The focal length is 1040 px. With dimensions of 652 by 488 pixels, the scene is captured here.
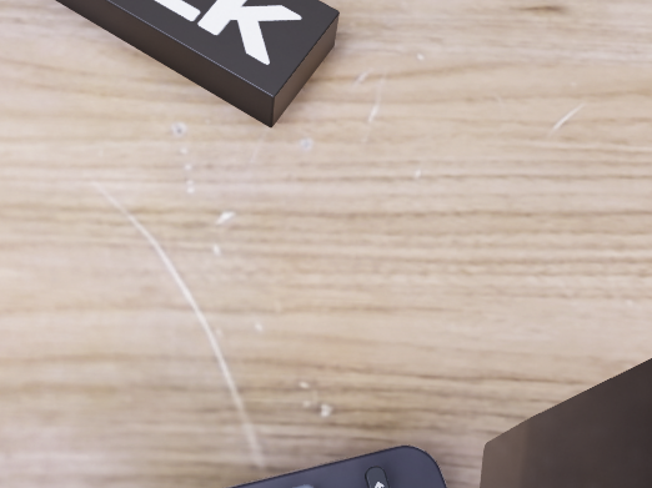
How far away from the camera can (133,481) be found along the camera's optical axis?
0.319 m

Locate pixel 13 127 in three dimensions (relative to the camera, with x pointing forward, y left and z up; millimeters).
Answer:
(362, 111, 41)

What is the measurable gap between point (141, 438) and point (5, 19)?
167 millimetres

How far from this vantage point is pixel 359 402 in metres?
0.334

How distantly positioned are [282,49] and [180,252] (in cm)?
7.9

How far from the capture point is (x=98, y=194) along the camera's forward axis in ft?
1.163

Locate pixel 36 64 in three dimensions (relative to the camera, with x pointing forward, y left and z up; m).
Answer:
(0.372, 0.106, 0.066)

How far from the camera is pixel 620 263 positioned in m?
0.360

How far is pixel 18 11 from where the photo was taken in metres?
0.380

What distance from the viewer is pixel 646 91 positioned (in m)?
0.388

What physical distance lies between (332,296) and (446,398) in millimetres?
49

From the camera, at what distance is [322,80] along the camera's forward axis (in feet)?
1.244

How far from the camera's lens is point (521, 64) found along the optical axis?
388mm

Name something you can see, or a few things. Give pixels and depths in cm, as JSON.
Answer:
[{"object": "black box", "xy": [250, 18], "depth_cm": 36.1}]
